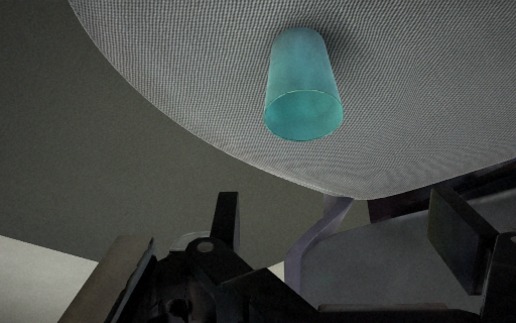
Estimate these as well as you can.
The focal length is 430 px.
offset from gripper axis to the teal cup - Left 0 centimeters, up 4 centimeters.
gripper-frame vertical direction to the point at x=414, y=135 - It's down in the gripper's frame.
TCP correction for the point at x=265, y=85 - Left 2 centimeters, up 1 centimeter.
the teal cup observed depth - 25 centimeters.
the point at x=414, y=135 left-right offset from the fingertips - Right 11 centimeters.
